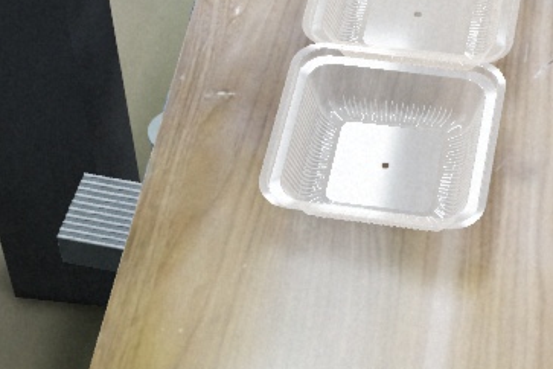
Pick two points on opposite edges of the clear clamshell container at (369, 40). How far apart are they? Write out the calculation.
Real size ≈ 14.7 cm
Edge pixels: (301, 48), (505, 82)
Apparent size = √((505 - 301)² + (82 - 48)²) = 207 px
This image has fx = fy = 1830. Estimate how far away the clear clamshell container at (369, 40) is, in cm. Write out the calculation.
Depth = focal length × real size / apparent size = 1830 × 14.7 / 207 = 130.0 cm
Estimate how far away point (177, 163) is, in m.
1.29
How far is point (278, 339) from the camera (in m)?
1.19
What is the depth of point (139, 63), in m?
2.56
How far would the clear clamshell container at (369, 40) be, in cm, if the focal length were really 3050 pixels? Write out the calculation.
Depth = focal length × real size / apparent size = 3050 × 14.7 / 207 = 216.6 cm
